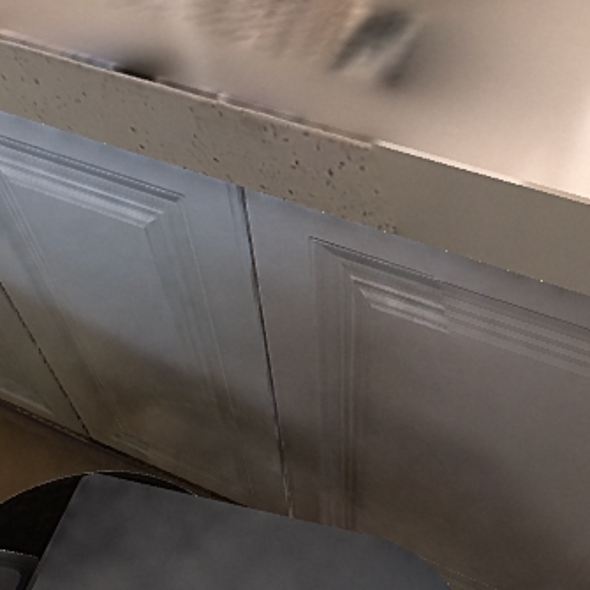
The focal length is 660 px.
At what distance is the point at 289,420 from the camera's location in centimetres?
71.7

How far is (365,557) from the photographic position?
274mm

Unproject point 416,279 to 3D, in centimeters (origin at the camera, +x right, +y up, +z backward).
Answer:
(9.0, 1.1, -47.5)

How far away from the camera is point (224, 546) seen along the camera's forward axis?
259 millimetres

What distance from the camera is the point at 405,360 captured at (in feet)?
1.772

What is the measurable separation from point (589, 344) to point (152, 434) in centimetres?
66.1

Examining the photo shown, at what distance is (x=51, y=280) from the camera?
2.445 feet

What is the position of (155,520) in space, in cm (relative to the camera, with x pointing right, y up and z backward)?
(-5.3, -8.9, -26.2)

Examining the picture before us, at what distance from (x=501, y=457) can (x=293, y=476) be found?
321 mm

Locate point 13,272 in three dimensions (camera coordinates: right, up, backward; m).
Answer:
(-0.309, 0.023, -0.772)

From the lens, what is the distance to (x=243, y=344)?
648 mm

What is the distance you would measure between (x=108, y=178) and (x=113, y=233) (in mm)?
61

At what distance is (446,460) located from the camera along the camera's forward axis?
2.043ft

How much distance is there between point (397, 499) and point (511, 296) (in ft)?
1.240

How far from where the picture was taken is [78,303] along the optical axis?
29.56 inches

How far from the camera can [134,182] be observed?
1.800 ft
